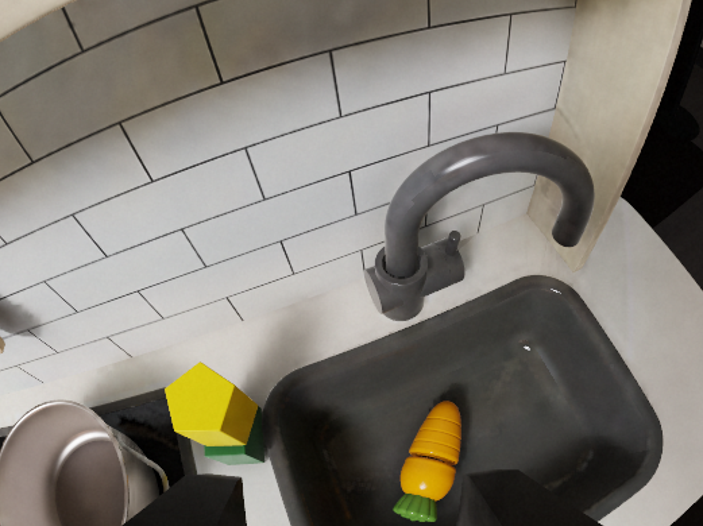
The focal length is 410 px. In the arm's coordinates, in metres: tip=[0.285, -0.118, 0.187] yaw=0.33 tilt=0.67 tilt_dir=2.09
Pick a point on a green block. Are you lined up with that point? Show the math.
Green block: at (240, 457)
Where the gripper would land, going straight down: (385, 510)
Error right in the picture ≈ -0.080 m
Error up in the picture ≈ 0.031 m
Picture right, in the arm's axes = (cos(yaw), sin(yaw)) = (cos(0.33), sin(0.33)) = (0.946, 0.324)
Picture up, in the arm's axes = (-sin(yaw), cos(yaw)) = (-0.324, 0.946)
Move = error right × picture right + error up × picture up = -0.080 × (0.946, 0.324) + 0.031 × (-0.324, 0.946) = (-0.086, 0.003) m
New position = tip + move = (0.285, -0.118) + (-0.086, 0.003) = (0.199, -0.115) m
Length of the move = √((-0.086)² + 0.003²) = 0.086 m
Lined up (within 0.02 m)? 0.086 ≥ 0.02, so no
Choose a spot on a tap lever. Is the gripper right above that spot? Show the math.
Tap lever: at (455, 266)
Where the gripper would land, going straight down: (385, 510)
Error right in the picture ≈ 0.056 m
Error up in the picture ≈ 0.149 m
Picture right, in the arm's axes = (cos(yaw), sin(yaw)) = (cos(0.33), sin(0.33)) = (0.946, 0.324)
Picture up, in the arm's axes = (-sin(yaw), cos(yaw)) = (-0.324, 0.946)
Move = error right × picture right + error up × picture up = 0.056 × (0.946, 0.324) + 0.149 × (-0.324, 0.946) = (0.005, 0.159) m
New position = tip + move = (0.285, -0.118) + (0.005, 0.159) = (0.290, 0.041) m
Length of the move = √(0.005² + 0.159²) = 0.159 m
Lined up (within 0.02 m)? 0.159 ≥ 0.02, so no
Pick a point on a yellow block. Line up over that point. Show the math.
Yellow block: at (199, 393)
Where the gripper would land, going straight down: (385, 510)
Error right in the picture ≈ -0.087 m
Error up in the picture ≈ 0.056 m
Picture right, in the arm's axes = (cos(yaw), sin(yaw)) = (cos(0.33), sin(0.33)) = (0.946, 0.324)
Picture up, in the arm's axes = (-sin(yaw), cos(yaw)) = (-0.324, 0.946)
Move = error right × picture right + error up × picture up = -0.087 × (0.946, 0.324) + 0.056 × (-0.324, 0.946) = (-0.100, 0.025) m
New position = tip + move = (0.285, -0.118) + (-0.100, 0.025) = (0.185, -0.093) m
Length of the move = √((-0.100)² + 0.025²) = 0.103 m
Lined up already (within 0.02 m)? 0.103 ≥ 0.02, so no
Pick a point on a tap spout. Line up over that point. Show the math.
Tap spout: at (441, 180)
Where the gripper would land, going straight down: (385, 510)
Error right in the picture ≈ 0.040 m
Error up in the picture ≈ 0.139 m
Picture right, in the arm's axes = (cos(yaw), sin(yaw)) = (cos(0.33), sin(0.33)) = (0.946, 0.324)
Picture up, in the arm's axes = (-sin(yaw), cos(yaw)) = (-0.324, 0.946)
Move = error right × picture right + error up × picture up = 0.040 × (0.946, 0.324) + 0.139 × (-0.324, 0.946) = (-0.007, 0.144) m
New position = tip + move = (0.285, -0.118) + (-0.007, 0.144) = (0.278, 0.026) m
Length of the move = √((-0.007)² + 0.144²) = 0.144 m
Lined up already (within 0.02 m)? 0.144 ≥ 0.02, so no
